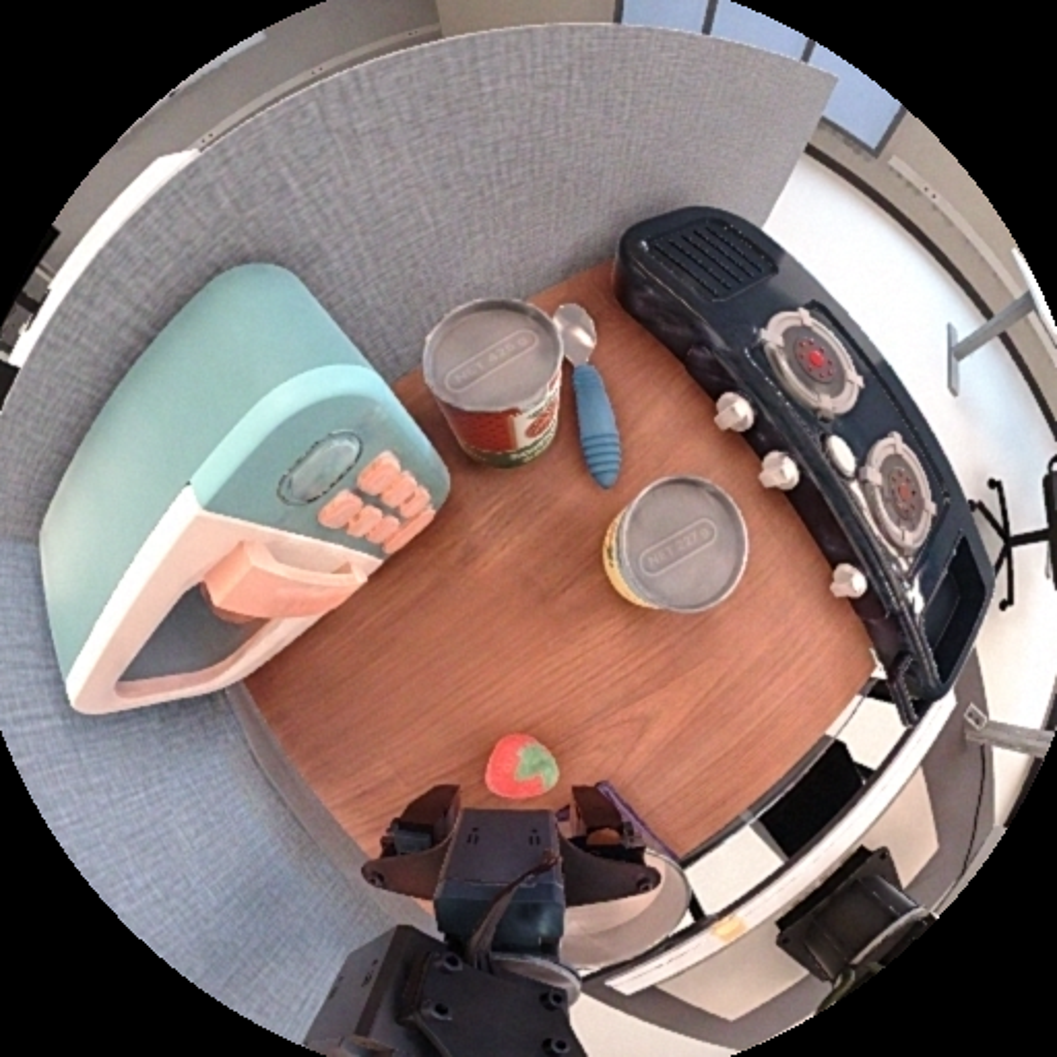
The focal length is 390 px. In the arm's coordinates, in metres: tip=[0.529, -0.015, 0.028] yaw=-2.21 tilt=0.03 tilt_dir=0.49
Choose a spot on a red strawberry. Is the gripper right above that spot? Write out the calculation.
Red strawberry: pixel (527, 775)
Going straight down, the gripper lands at: (516, 782)
Error right in the picture: about 0.005 m
Error up in the picture: about 0.003 m
Picture right, in the arm's axes = (cos(yaw), sin(yaw)) = (cos(-2.21), sin(-2.21)) = (-0.597, -0.803)
Picture up, in the arm's axes = (-sin(yaw), cos(yaw)) = (0.803, -0.597)
Move = error right * picture right + error up * picture up = 0.005 * (-0.597, -0.803) + 0.003 * (0.803, -0.597) = (-0.001, -0.006) m
Target = tip + move = (0.529, -0.015) + (-0.001, -0.006) = (0.528, -0.021) m
Length of the move = sqrt((-0.001)^2 + (-0.006)^2) = 0.006 m
Lined up (within 0.02 m)? 0.006 < 0.02, so yes
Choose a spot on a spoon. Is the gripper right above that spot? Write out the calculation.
Spoon: pixel (597, 409)
Going straight down, the gripper lands at: (516, 782)
Error right in the picture: about 0.047 m
Error up in the picture: about 0.208 m
Picture right, in the arm's axes = (cos(yaw), sin(yaw)) = (cos(-2.21), sin(-2.21)) = (-0.597, -0.803)
Picture up, in the arm's axes = (-sin(yaw), cos(yaw)) = (0.803, -0.597)
Move = error right * picture right + error up * picture up = 0.047 * (-0.597, -0.803) + 0.208 * (0.803, -0.597) = (0.139, -0.162) m
Target = tip + move = (0.529, -0.015) + (0.139, -0.162) = (0.668, -0.177) m
Length of the move = sqrt(0.139^2 + (-0.162)^2) = 0.213 m
Lined up (within 0.02 m)? 0.213 >= 0.02, so no
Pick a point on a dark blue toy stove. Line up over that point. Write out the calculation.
Dark blue toy stove: pixel (758, 362)
Going straight down, the gripper lands at: (516, 782)
Error right in the picture: about 0.153 m
Error up in the picture: about 0.238 m
Picture right, in the arm's axes = (cos(yaw), sin(yaw)) = (cos(-2.21), sin(-2.21)) = (-0.597, -0.803)
Picture up, in the arm's axes = (-sin(yaw), cos(yaw)) = (0.803, -0.597)
Move = error right * picture right + error up * picture up = 0.153 * (-0.597, -0.803) + 0.238 * (0.803, -0.597) = (0.100, -0.265) m
Target = tip + move = (0.529, -0.015) + (0.100, -0.265) = (0.629, -0.280) m
Length of the move = sqrt(0.100^2 + (-0.265)^2) = 0.283 m
Lined up already (within 0.02 m)? 0.283 >= 0.02, so no
